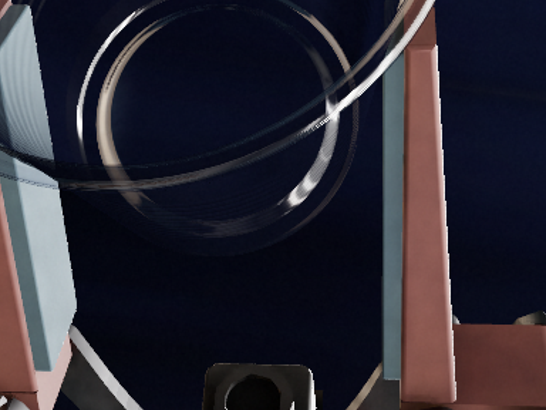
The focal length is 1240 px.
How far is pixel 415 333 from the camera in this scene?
0.198 meters

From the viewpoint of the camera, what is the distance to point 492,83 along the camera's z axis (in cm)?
169.3

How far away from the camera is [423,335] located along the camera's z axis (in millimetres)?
198

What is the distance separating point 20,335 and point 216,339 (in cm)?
134.4

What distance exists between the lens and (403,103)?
0.584ft

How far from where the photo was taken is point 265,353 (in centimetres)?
154.2

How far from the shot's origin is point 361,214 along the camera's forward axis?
64.40 inches

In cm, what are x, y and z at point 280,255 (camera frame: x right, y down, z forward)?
(1.0, 6.4, 157.9)

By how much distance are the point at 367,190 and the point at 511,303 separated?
239 millimetres

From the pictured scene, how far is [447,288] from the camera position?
0.193m

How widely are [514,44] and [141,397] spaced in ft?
2.276

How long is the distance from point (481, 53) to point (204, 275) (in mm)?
497

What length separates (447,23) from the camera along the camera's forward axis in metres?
1.700

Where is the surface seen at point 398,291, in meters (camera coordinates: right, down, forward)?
(0.020, 0.013, 0.195)

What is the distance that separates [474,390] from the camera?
8.15 inches

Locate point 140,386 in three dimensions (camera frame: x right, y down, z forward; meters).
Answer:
(-0.165, 0.225, 1.536)
